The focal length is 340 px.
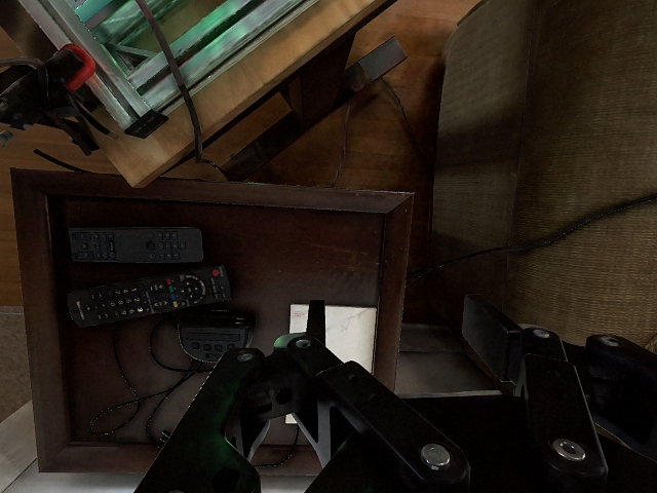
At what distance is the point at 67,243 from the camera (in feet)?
1.499

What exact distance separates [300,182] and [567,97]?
0.769 meters

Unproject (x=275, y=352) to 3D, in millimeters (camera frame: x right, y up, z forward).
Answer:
(-18, -37, 118)

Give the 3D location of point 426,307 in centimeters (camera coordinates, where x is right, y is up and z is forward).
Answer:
(35.0, -21.8, 120.6)

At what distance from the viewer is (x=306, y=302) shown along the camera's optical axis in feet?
1.602

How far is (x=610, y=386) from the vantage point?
0.106 m

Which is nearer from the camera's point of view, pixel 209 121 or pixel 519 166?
pixel 209 121

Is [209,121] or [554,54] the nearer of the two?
[209,121]

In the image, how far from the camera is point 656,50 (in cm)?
40.6

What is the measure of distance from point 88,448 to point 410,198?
58.5cm

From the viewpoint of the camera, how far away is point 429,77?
107.4 cm

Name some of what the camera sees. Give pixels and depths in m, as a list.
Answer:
- black power cord [570,228]: 0.459 m
- black alarm clock [203,340]: 0.446 m
- black remote control [93,306]: 0.447 m

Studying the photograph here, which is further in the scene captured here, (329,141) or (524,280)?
(329,141)

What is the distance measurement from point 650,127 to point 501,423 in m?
0.529

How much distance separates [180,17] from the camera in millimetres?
365

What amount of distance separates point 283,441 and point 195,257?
1.038 feet

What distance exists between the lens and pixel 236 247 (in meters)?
0.470

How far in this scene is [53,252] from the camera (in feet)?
1.479
